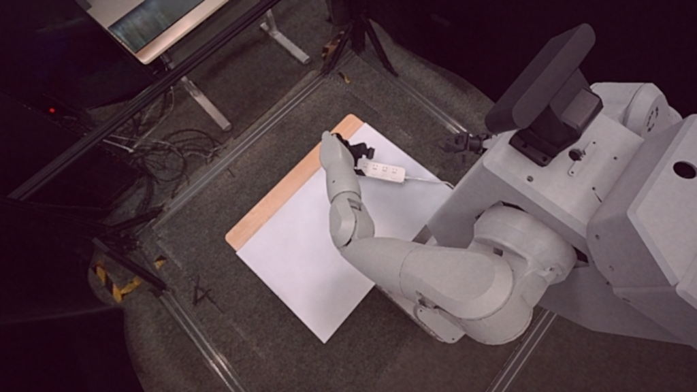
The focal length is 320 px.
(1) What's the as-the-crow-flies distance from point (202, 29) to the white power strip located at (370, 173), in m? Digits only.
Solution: 1.59
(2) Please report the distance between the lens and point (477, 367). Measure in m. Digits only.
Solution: 1.71
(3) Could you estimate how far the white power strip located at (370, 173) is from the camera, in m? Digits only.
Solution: 1.35
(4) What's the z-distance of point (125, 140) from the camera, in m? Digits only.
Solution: 2.21
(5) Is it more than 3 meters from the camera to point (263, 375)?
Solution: No
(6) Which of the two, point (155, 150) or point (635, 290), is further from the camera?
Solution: point (155, 150)
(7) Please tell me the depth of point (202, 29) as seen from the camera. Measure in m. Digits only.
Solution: 2.05
